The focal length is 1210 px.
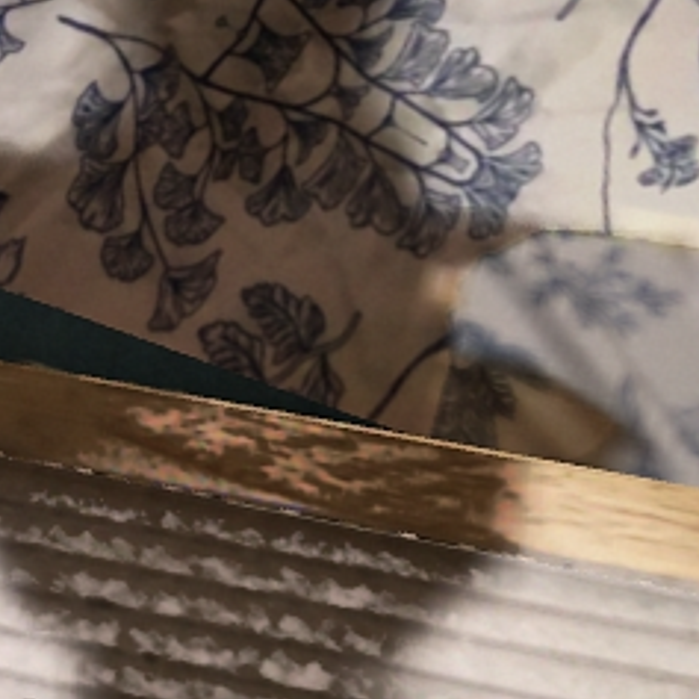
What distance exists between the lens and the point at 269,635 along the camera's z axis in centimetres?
19.5

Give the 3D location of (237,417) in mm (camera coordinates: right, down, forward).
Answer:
(-18, 11, 197)

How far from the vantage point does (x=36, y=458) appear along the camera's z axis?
0.20m

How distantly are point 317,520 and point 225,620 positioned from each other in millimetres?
22

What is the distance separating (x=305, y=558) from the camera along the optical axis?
19.7 centimetres

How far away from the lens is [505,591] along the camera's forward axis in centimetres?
19.4

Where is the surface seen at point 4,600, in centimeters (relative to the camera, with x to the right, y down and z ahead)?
(-5.7, 4.2, 19.9)

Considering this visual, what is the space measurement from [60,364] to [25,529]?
0.146ft

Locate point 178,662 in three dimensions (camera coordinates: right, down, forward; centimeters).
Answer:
(-2.8, 5.0, 19.6)

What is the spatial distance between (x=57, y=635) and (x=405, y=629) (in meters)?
0.06

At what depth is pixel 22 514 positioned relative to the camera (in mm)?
201

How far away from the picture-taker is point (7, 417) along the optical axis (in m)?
0.20

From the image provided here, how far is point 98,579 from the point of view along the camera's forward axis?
199 millimetres

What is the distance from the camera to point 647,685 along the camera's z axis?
0.624ft

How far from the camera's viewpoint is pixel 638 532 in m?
0.19

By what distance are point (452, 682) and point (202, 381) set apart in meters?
0.07
